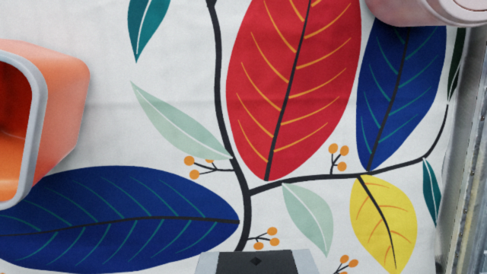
the point at (48, 54) lateral offset from the gripper axis = 0.232 metres to the left
the point at (374, 125) sideways correction = 0.188 metres to the right
TCP correction for the point at (390, 41) = 0.197 metres to the right, then 0.124 metres up
depth of the point at (48, 54) = 0.374 metres
measured depth of the point at (374, 125) = 0.484 metres
